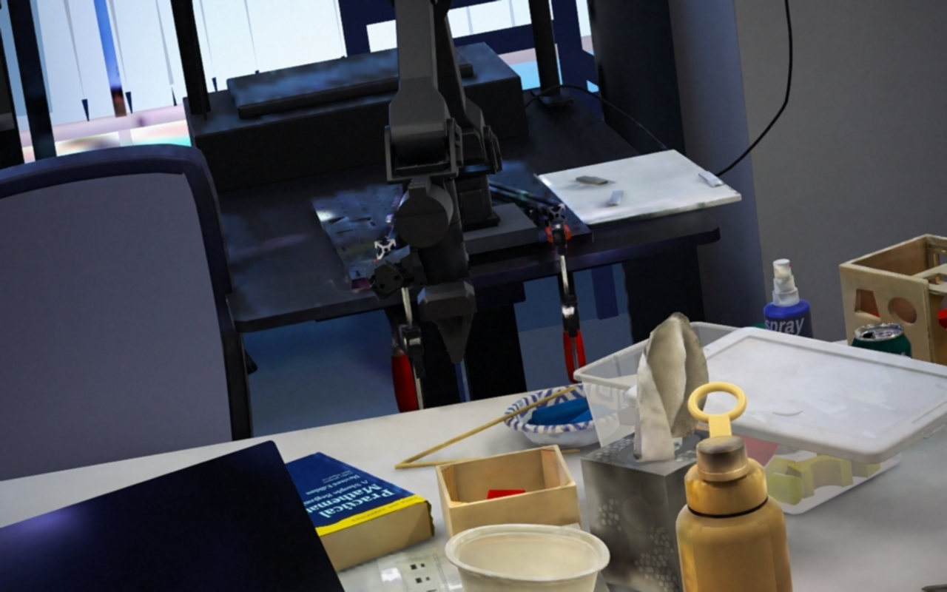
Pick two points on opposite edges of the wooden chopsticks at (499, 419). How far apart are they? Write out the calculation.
True span ≈ 21.7 cm
Opposite edges: (401, 463), (577, 385)
Span in the image = sqrt((577 - 401)^2 + (463 - 385)^2) = 193 px
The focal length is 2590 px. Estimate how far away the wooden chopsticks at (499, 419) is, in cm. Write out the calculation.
Depth = focal length * true span / span in the image = 2590 * 21.7 / 193 = 291.2 cm
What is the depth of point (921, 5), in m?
4.14
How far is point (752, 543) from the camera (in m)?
2.09
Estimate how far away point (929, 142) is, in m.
4.20
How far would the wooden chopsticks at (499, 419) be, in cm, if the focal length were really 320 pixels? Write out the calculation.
Depth = focal length * true span / span in the image = 320 * 21.7 / 193 = 36.0 cm
